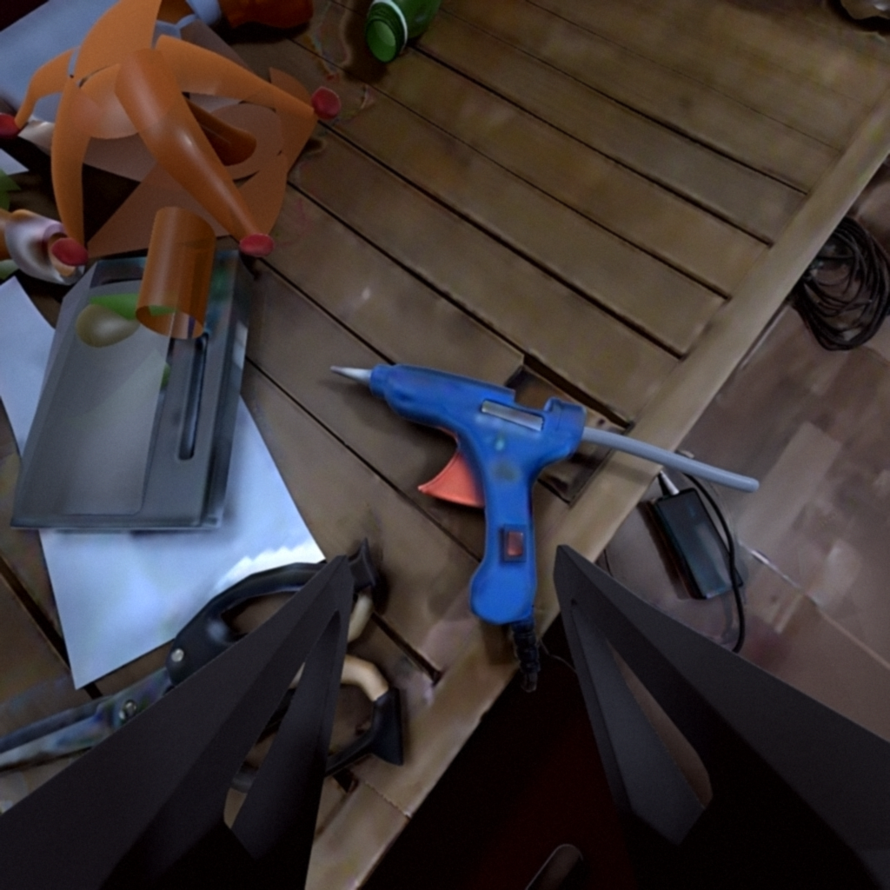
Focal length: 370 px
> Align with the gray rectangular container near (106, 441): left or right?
To bring the tool in line with the gray rectangular container near (106, 441), nudge it left.
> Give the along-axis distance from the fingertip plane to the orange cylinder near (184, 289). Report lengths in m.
The forward distance from the fingertips along the gripper's axis to the orange cylinder near (184, 289) is 0.107 metres.
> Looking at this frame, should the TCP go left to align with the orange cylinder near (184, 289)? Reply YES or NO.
YES
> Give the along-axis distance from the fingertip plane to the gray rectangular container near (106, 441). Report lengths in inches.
Measured along the approach axis, the fingertips are short of the gray rectangular container near (106, 441) by 2.8 inches.
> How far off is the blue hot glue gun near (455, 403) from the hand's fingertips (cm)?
The straight-line distance between the gripper tips and the blue hot glue gun near (455, 403) is 7.7 centimetres.
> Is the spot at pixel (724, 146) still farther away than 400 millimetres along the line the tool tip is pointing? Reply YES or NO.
NO
